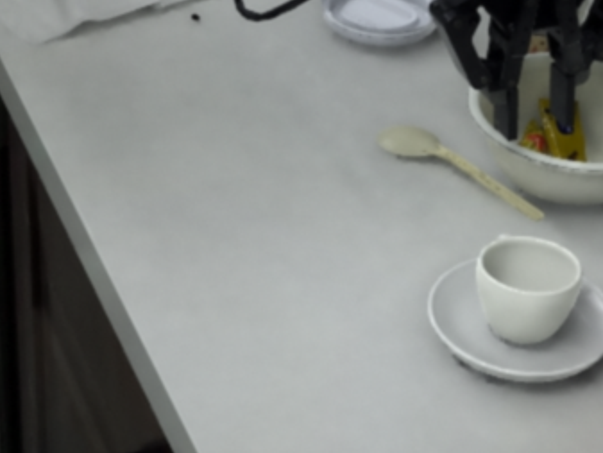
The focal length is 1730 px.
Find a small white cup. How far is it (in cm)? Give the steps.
Location: (516, 308)
Edges: (515, 341), (536, 238)
Size in pixels = √((536 − 515)² + (341 − 238)²) = 105 px
True size ≈ 6.8 cm
Depth = focal length × true size / size in pixels = 1730 × 6.8 / 105 = 112.0 cm
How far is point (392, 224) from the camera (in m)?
1.17
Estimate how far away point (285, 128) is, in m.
1.26
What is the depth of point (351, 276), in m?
1.11
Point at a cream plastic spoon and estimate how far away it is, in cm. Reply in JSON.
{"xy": [401, 136], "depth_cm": 124.2}
